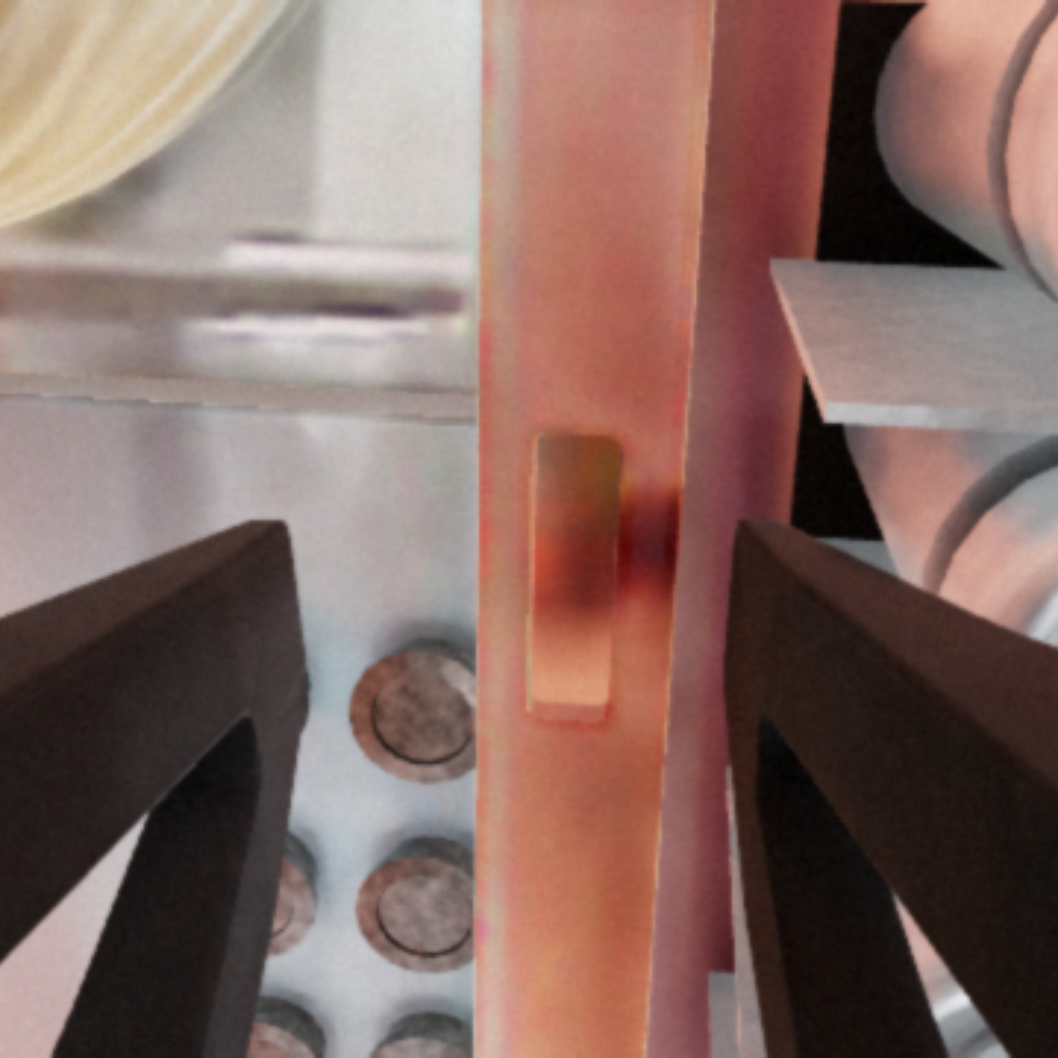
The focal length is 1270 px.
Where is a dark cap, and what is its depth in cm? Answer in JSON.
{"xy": [401, 703], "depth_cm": 20.3}
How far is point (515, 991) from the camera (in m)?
0.10
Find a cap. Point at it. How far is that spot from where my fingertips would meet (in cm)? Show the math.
Where the fingertips would meet: at (514, 597), depth: about 9.1 cm
Cap: at (433, 897), depth: about 21.5 cm
Ahead = object depth - fingertip depth = 21.5 - 9.1 = 12.4 cm
Right of the fingertips: about -1.8 cm
Down from the fingertips: about 5.8 cm
Distance = sqrt(ahead^2 + right^2 + down^2) = sqrt(12.4^2 + (-1.8)^2 + 5.8^2) = 13.8 cm
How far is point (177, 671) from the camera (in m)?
0.06
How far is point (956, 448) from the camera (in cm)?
12.2
